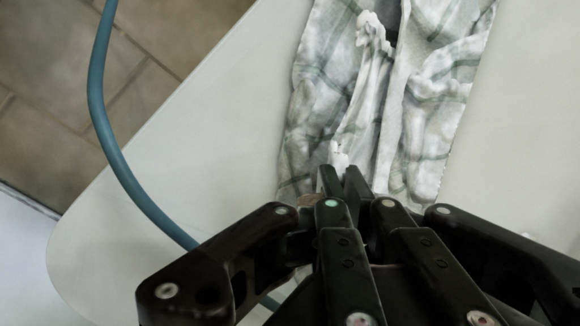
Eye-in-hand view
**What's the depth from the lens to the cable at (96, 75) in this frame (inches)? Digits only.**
8.2

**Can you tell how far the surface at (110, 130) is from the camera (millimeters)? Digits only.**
196

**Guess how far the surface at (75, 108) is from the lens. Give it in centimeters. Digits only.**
91.6

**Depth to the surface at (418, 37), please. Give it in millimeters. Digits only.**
182

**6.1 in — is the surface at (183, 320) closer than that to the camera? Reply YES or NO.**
YES

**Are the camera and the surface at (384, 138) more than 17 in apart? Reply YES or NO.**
NO

